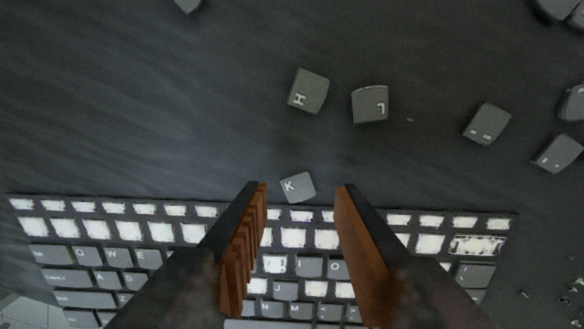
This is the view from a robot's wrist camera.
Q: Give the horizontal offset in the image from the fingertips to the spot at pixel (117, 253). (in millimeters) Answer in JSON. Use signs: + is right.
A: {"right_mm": -109}
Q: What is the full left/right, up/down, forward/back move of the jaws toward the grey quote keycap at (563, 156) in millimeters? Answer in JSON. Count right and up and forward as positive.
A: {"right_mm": 121, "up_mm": 12, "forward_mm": 24}
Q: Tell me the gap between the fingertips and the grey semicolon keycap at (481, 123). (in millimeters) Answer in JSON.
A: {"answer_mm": 87}
